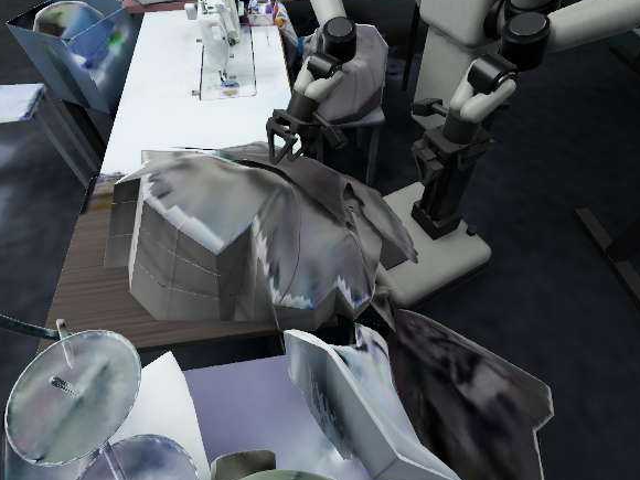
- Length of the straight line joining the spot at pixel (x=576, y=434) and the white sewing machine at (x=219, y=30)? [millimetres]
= 1721
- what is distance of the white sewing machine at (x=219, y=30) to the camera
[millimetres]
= 1091
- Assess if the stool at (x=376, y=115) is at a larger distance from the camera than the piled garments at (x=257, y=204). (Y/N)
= Y
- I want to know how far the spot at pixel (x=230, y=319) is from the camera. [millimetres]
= 764
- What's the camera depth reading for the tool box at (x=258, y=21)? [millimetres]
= 1478
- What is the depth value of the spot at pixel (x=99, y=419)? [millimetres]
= 484
